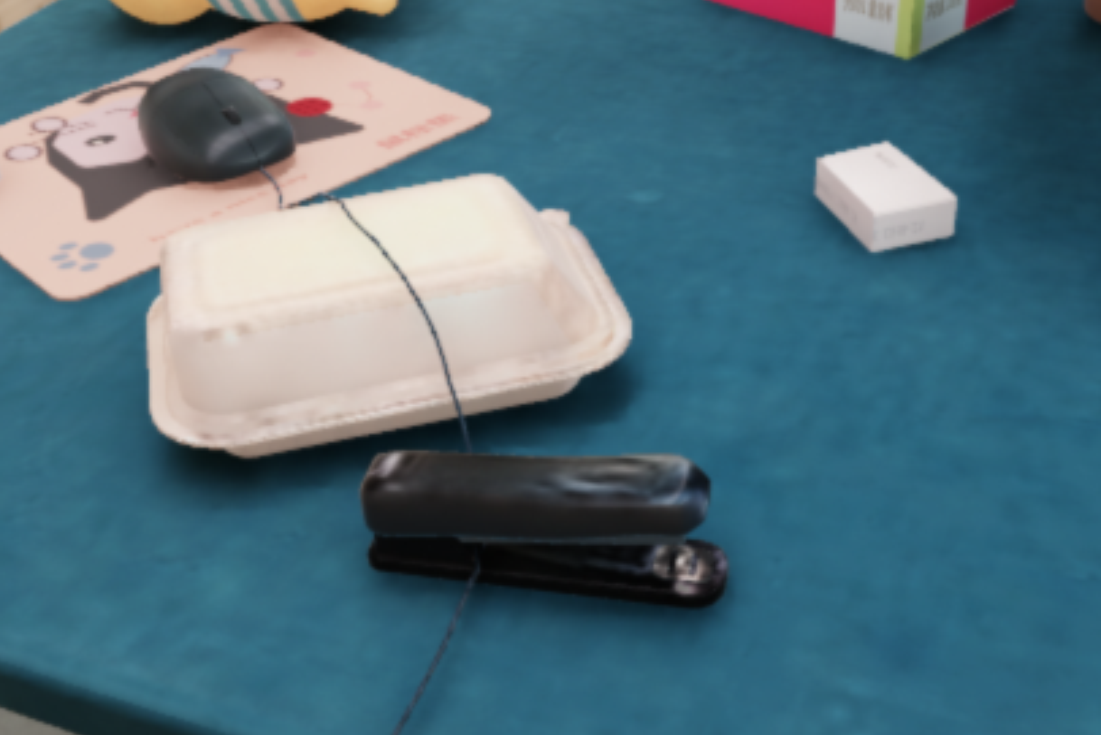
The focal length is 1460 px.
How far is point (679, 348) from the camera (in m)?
0.600
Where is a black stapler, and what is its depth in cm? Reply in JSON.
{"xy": [635, 516], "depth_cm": 44.9}
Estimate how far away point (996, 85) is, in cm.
78.1
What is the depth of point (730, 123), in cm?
76.8
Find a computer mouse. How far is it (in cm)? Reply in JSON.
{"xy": [202, 112], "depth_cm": 75.0}
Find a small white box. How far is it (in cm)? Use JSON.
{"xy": [904, 215], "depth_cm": 64.1}
